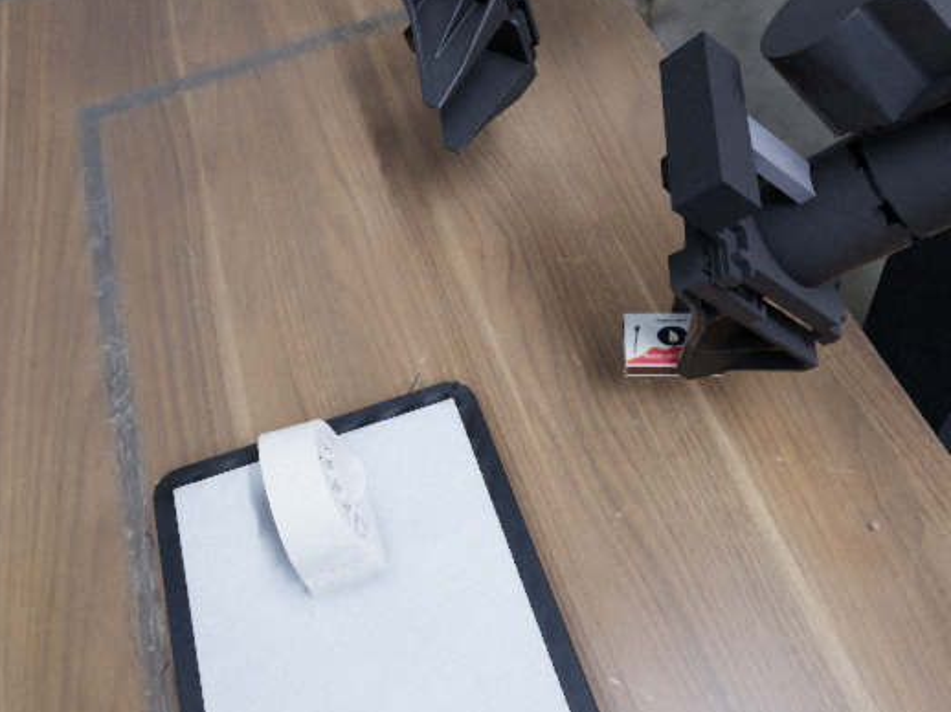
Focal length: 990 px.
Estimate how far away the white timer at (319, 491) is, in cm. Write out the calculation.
Physical size ≈ 10.0 cm
Edge pixels: (297, 425), (350, 585)
Size in pixels = √((350 - 297)² + (585 - 425)²) = 169 px
Depth = focal length × physical size / size in pixels = 990 × 10.0 / 169 = 58.6 cm
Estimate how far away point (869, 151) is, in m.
0.43
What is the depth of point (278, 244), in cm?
75.9
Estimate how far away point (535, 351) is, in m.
0.66
